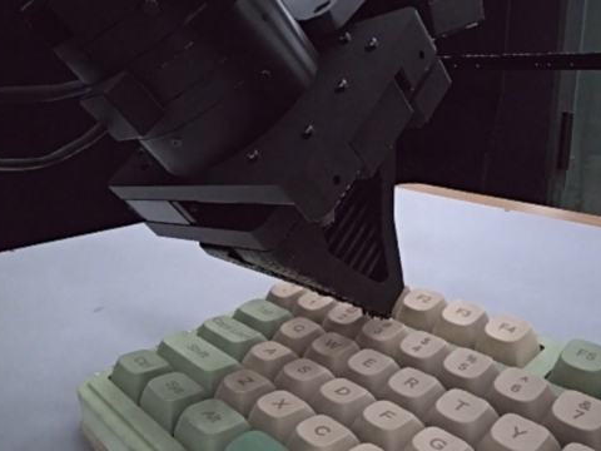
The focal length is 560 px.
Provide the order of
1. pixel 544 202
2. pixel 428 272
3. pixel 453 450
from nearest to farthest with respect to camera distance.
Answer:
pixel 453 450, pixel 428 272, pixel 544 202

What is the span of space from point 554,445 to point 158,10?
0.156 m

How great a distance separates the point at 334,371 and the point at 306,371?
0.013 m

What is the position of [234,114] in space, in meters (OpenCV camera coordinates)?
(-0.017, -0.028, 0.141)

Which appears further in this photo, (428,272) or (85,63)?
(428,272)

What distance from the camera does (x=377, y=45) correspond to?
0.466 ft

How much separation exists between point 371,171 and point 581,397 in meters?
0.100

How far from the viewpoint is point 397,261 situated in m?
0.213

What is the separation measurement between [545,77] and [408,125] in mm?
1544

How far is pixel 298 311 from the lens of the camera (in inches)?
9.68

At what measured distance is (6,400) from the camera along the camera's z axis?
0.795 ft

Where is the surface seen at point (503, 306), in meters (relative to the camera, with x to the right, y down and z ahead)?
(0.116, 0.046, 0.318)

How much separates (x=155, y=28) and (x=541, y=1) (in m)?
1.607

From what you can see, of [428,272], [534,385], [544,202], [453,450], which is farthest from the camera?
[544,202]

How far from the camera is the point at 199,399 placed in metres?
0.192

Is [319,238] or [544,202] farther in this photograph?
[544,202]

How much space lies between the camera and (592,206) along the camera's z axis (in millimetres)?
1780

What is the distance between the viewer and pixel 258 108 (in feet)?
0.468

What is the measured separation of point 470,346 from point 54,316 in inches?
9.13

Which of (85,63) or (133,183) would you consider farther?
(133,183)

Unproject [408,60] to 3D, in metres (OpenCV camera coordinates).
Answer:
(0.028, -0.042, 0.142)

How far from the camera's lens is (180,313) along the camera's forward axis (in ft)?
1.055

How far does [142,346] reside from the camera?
0.286 metres
